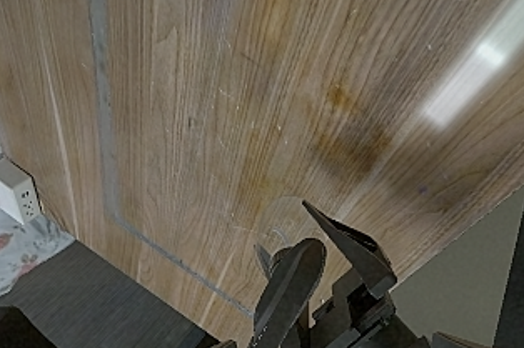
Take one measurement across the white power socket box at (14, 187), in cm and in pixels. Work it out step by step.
Physical size ≈ 15.3 cm
Edges: (2, 158), (28, 222)
Size in the image = √((28 − 2)² + (222 − 158)²) = 69 px
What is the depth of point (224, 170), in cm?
55.1
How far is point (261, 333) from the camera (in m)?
0.264
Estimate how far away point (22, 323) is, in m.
0.054
